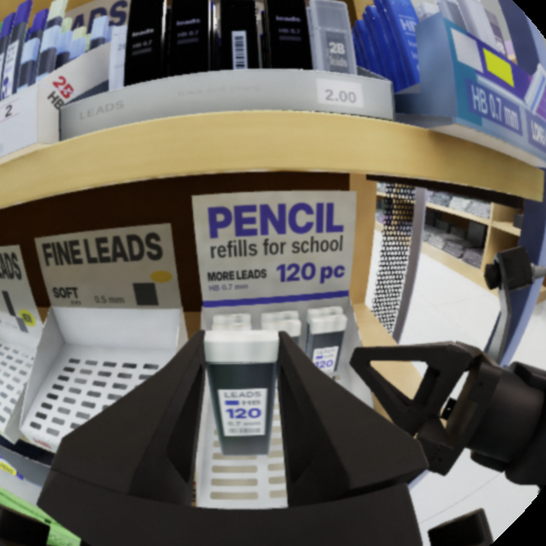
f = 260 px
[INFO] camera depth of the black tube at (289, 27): 8.7 cm.
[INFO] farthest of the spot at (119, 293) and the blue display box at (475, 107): The spot at (119, 293).
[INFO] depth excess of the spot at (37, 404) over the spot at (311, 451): 8.7 cm.
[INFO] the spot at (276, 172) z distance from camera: 36.6 cm.
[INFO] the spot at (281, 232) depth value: 20.1 cm.
